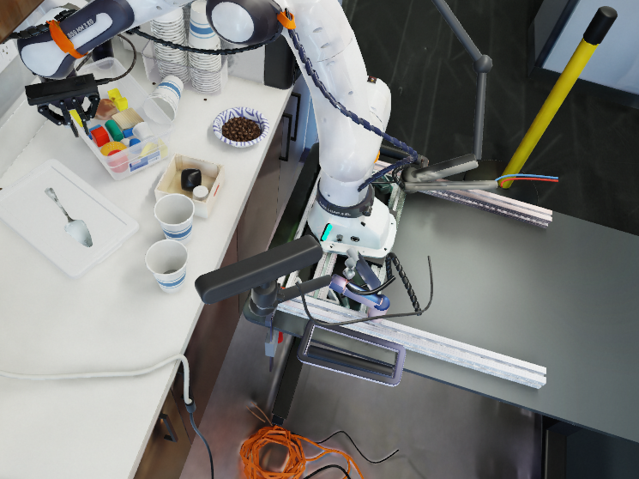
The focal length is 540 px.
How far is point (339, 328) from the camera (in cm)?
121.6
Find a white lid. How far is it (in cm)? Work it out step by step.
Pixel: (74, 257)
Edges: (34, 248), (88, 183)
Size in pixels = √((88 − 34)² + (248 − 183)²) = 85 px
Actual size ≈ 20.7 cm
Depth = focal length × actual size / size in pixels = 540 × 20.7 / 85 = 131.5 cm
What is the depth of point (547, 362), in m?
1.248
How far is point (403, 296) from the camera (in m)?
1.300
